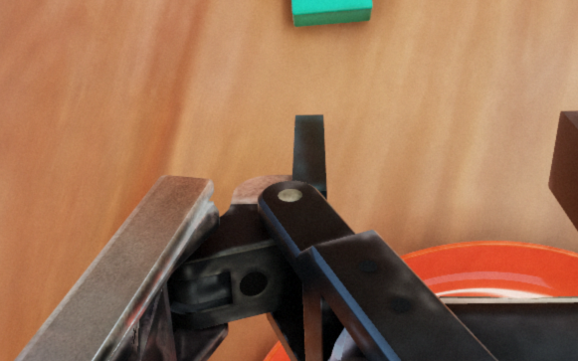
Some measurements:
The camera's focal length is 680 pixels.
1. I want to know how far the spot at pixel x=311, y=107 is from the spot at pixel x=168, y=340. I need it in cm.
~15.8 centimeters
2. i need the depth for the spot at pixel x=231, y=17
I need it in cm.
~26.0 centimeters
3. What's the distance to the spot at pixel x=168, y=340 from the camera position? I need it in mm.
~107 millimeters
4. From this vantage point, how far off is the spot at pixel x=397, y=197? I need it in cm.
~24.7 centimeters
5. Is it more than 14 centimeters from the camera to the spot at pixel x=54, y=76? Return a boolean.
true
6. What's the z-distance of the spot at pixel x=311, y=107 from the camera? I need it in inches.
~10.0 inches
